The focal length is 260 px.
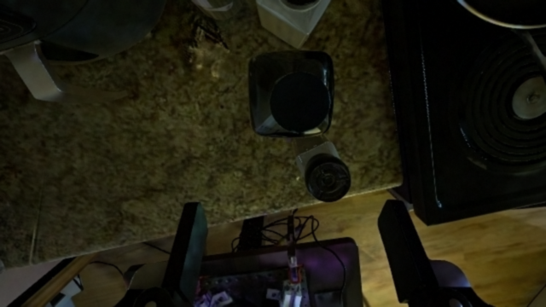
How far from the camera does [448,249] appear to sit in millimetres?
1556

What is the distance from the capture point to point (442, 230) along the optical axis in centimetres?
152.5

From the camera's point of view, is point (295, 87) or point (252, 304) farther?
point (252, 304)

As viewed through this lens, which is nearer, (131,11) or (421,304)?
(421,304)

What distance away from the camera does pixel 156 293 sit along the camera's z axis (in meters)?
0.088

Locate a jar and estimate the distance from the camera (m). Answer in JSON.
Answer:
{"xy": [301, 26], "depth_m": 0.293}

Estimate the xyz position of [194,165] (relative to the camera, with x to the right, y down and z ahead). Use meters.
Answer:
(-0.139, 0.022, 0.471)

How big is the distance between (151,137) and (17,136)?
0.235 meters

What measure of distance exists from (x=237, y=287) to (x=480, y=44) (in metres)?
0.685

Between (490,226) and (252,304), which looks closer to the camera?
(252,304)

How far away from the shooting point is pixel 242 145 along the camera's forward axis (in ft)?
1.511

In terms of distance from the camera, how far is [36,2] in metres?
0.218

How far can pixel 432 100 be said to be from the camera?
15.29 inches

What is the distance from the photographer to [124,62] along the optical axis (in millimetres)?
427

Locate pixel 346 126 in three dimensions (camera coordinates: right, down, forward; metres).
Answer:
(0.126, -0.046, 0.450)

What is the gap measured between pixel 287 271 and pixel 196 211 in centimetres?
60.0

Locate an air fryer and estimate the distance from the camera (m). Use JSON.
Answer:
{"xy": [72, 44], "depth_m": 0.296}

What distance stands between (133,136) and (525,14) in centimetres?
60.0

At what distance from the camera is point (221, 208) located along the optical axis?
49.2 centimetres
